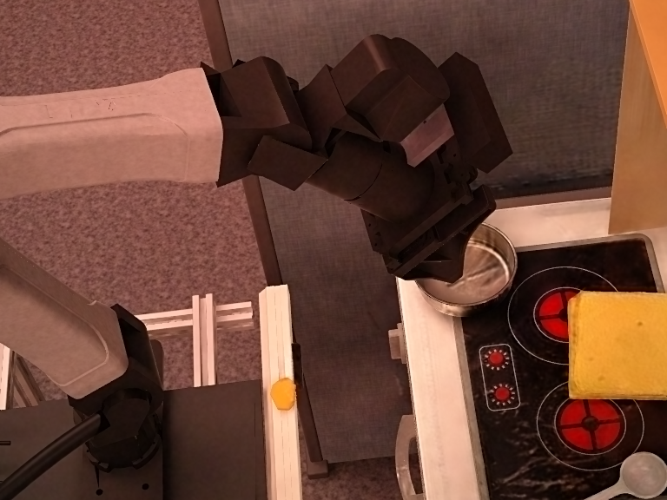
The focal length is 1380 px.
<question>What's the front-to-back distance from the ladle near <640, 467> to the point at <311, 229>, relative to the camera in feet? Format: JSON</question>
<answer>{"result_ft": 1.0}</answer>
<question>how far between the ladle near <640, 467> and the door handle near <403, 478>
Measure in feet. Format: JSON</question>
<answer>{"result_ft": 0.9}</answer>
<question>Measure the point at <534, 186> to the point at <587, 305>, straight line. Measure in feet. Format: JSON</question>
<answer>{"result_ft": 0.7}</answer>
